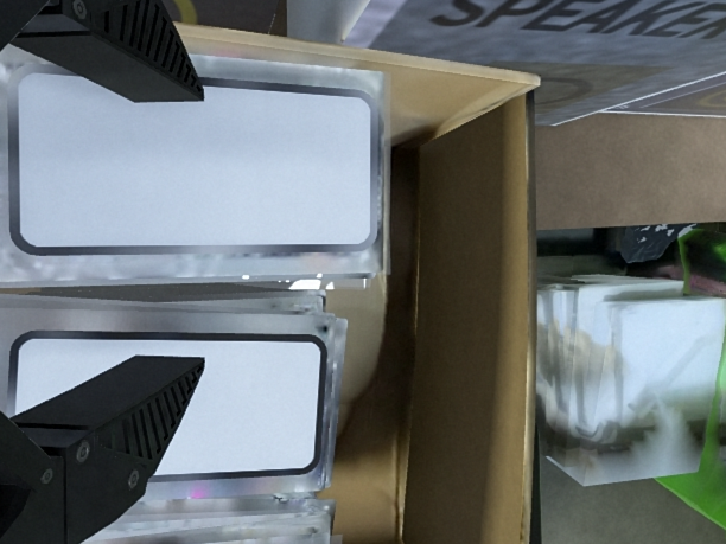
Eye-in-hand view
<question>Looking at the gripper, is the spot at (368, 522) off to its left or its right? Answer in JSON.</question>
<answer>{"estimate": "right"}</answer>
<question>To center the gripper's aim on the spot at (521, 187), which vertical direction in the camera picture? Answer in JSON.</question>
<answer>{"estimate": "up"}</answer>
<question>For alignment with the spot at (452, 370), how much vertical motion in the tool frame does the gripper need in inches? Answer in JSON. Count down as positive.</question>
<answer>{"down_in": 4}</answer>
